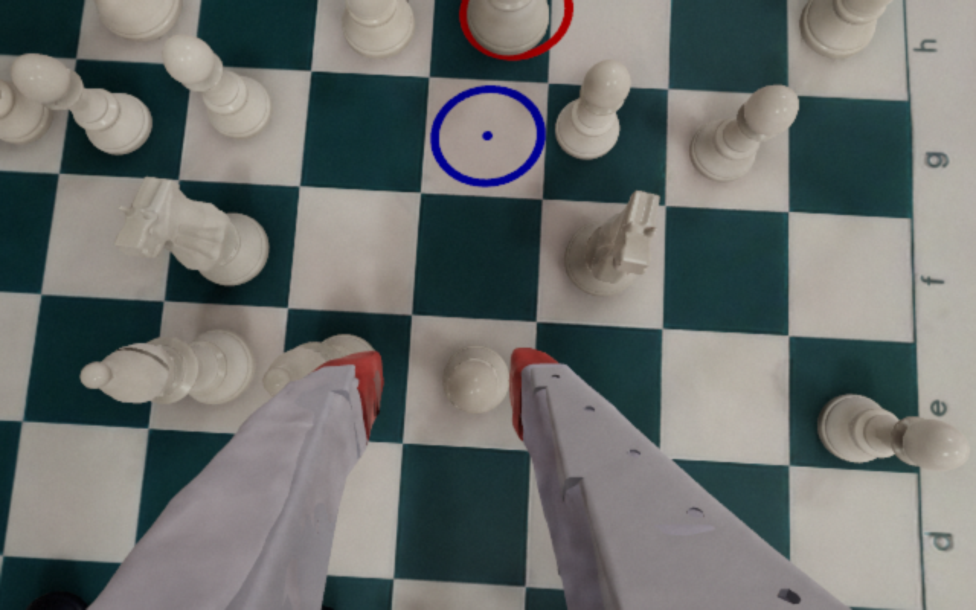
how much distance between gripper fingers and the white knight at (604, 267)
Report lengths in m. 0.054 m
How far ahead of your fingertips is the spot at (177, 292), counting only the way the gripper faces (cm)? 5.2 cm
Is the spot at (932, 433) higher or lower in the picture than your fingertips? lower
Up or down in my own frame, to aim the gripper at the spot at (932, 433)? down
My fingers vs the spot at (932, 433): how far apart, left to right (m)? right by 0.113 m
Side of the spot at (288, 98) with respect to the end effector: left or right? left
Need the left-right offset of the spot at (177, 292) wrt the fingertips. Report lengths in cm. left by 8.7 cm
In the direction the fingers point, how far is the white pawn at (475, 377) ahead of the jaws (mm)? 13 mm
